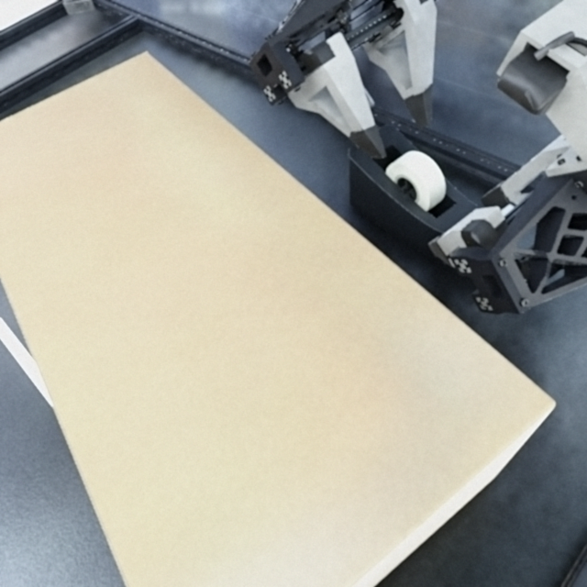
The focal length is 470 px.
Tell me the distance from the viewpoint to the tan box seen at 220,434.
0.214 m
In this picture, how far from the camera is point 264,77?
0.342 m
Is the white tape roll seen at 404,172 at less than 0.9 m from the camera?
yes
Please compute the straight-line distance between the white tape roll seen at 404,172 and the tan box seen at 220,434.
0.271 m
